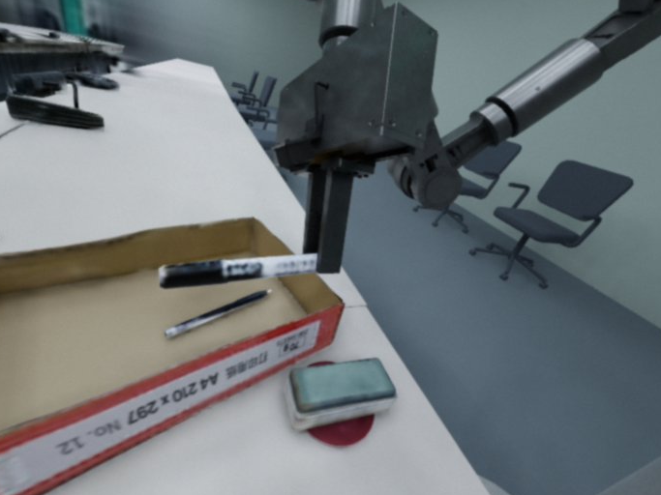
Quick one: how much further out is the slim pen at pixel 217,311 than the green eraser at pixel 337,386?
About 0.064 meters.
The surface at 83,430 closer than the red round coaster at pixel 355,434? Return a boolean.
True
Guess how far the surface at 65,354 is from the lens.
About 0.267 meters.
